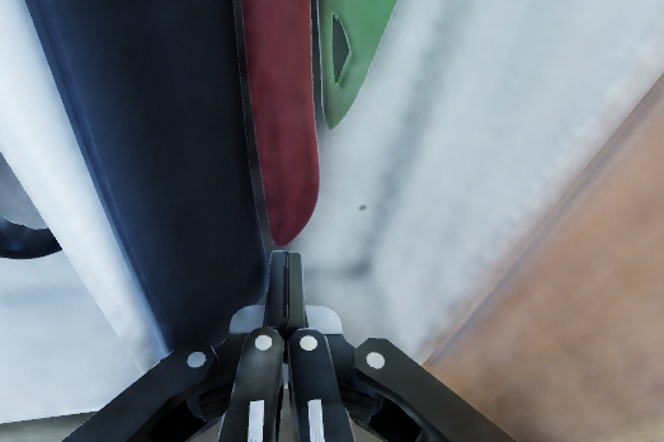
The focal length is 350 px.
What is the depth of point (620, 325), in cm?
6.5
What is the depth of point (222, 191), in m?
0.099
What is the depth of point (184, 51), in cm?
6.9
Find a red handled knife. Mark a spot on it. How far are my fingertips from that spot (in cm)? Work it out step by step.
Where the fingertips would meet: at (286, 268), depth ≈ 14.4 cm
Red handled knife: at (274, 120), depth ≈ 9.0 cm
Ahead = object depth − fingertip depth = 9.0 − 14.4 = -5.4 cm
Right of the fingertips ≈ -0.3 cm
Down from the fingertips ≈ -4.4 cm
Straight-line distance = √(ahead² + right² + down²) = √((-5.4)² + (-0.3)² + (-4.4)²) = 7.0 cm
